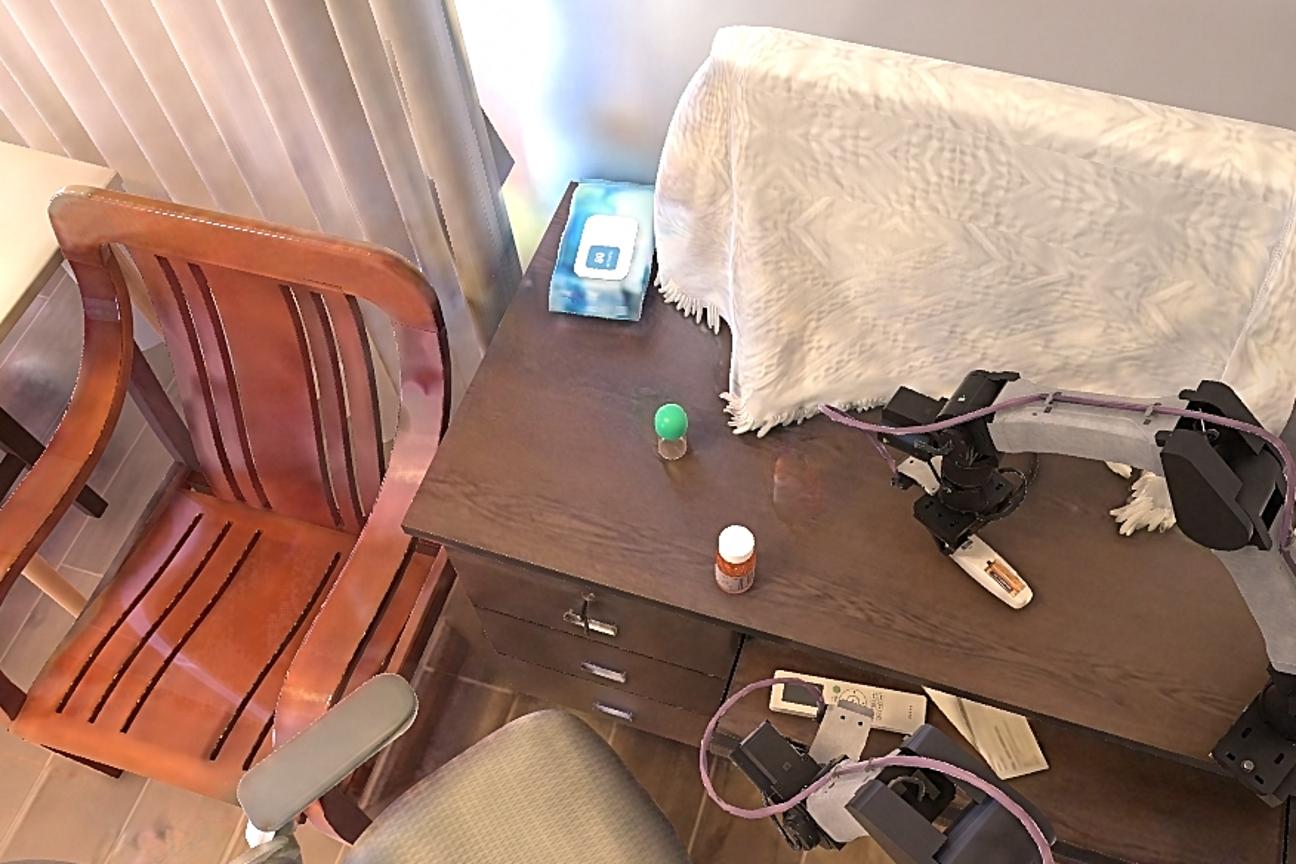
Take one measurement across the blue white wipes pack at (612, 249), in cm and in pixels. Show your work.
Physical span ≈ 13.1 cm
Endpoints: (560, 243), (652, 254)
Apparent span = √((652 - 560)² + (254 - 243)²) = 93 px
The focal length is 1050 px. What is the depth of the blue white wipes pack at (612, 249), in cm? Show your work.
Depth = focal length × physical span / apparent span = 1050 × 13.1 / 93 = 147.9 cm
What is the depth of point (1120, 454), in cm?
96.7
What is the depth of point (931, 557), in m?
1.302
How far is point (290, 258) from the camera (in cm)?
142.9
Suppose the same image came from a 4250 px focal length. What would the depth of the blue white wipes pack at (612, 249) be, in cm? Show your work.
Depth = focal length × physical span / apparent span = 4250 × 13.1 / 93 = 598.7 cm
